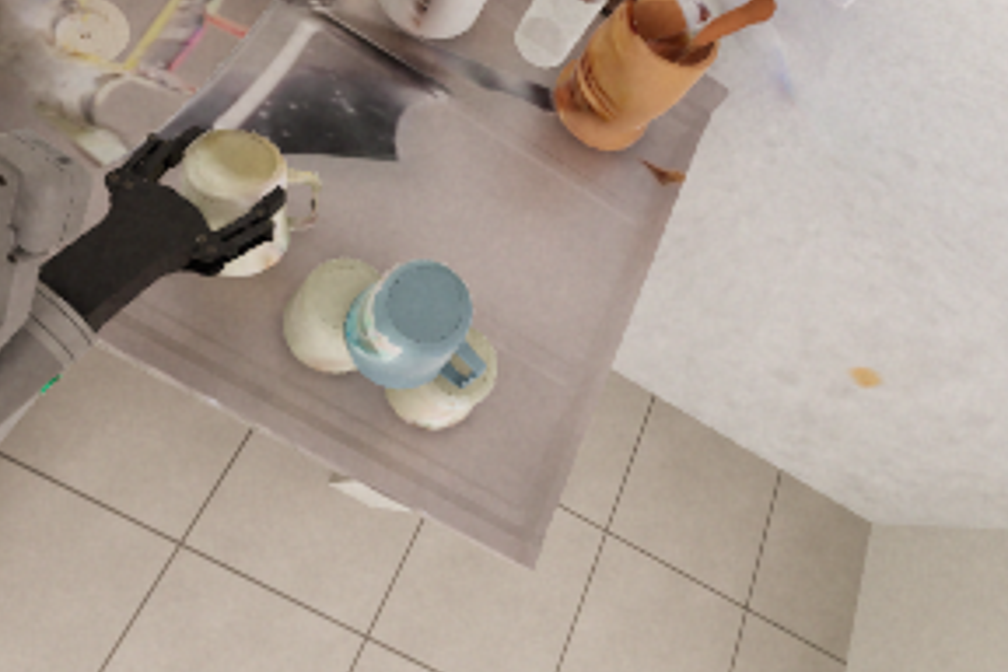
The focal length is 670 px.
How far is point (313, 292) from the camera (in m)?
0.508
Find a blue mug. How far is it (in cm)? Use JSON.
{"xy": [425, 309], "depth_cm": 44.4}
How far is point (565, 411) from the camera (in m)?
0.634
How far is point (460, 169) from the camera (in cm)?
68.0
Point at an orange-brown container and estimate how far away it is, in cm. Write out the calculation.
Pixel: (586, 96)
Edge pixels: (570, 130), (701, 0)
Apparent size = √((701 - 570)² + (130 - 0)²) = 185 px
Real size ≈ 18.0 cm
Depth = focal length × real size / apparent size = 670 × 18.0 / 185 = 65.2 cm
